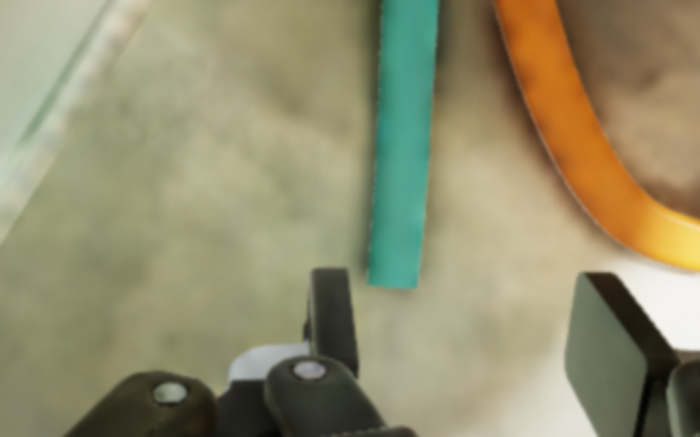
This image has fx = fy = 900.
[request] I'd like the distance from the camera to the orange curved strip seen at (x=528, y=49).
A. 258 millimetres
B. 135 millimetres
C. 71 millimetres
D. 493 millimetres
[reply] A
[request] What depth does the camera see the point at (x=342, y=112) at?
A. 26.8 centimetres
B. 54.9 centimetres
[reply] A
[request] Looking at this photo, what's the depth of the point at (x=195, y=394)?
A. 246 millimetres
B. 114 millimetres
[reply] B
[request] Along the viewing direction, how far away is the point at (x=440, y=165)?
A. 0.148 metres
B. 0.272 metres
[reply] B
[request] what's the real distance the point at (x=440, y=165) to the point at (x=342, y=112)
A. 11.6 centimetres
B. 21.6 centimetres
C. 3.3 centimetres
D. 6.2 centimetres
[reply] C
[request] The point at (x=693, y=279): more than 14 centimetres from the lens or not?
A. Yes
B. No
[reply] A
